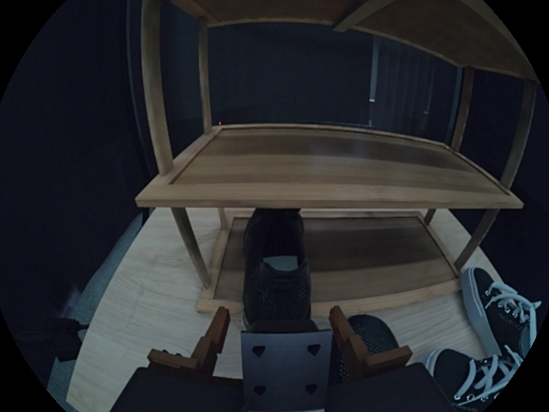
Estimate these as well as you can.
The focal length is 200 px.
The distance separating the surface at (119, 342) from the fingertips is 24.7cm.
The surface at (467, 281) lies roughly 32.7cm from the fingertips.
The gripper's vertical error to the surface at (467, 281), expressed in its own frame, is 5.7cm down.
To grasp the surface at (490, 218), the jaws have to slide right.
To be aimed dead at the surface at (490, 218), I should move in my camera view up.
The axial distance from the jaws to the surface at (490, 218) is 6.3cm.
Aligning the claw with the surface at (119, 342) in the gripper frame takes 21.8cm left and 11.5cm down.
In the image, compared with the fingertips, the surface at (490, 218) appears higher.
